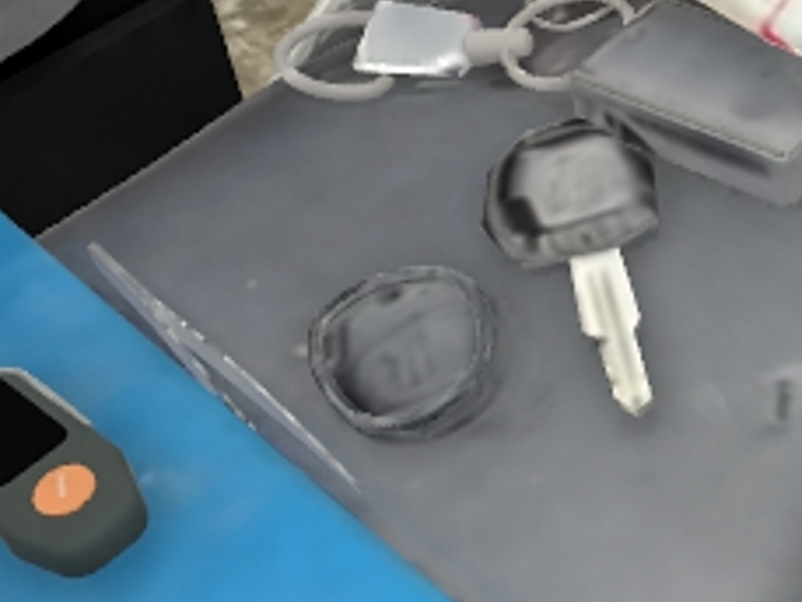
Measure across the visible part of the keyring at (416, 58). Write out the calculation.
Real span ≈ 8.1 cm
Edge pixels: (302, 90), (626, 2)
Apparent span = √((626 − 302)² + (90 − 2)²) = 336 px
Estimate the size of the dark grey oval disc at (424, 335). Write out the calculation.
Real span ≈ 3.9 cm
Edge pixels: (329, 400), (483, 297)
Apparent span = √((483 − 329)² + (400 − 297)²) = 185 px
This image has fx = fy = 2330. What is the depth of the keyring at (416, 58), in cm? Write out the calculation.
Distance = focal length × real span / apparent span = 2330 × 8.1 / 336 = 56.2 cm
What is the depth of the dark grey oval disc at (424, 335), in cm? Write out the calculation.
Distance = focal length × real span / apparent span = 2330 × 3.9 / 185 = 49.1 cm
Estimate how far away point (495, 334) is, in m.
0.484
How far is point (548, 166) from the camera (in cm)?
50.5
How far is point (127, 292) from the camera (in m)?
0.516
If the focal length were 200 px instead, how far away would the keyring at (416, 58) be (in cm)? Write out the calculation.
Distance = focal length × real span / apparent span = 200 × 8.1 / 336 = 4.8 cm
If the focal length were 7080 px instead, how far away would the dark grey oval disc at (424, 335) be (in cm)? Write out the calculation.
Distance = focal length × real span / apparent span = 7080 × 3.9 / 185 = 149.3 cm
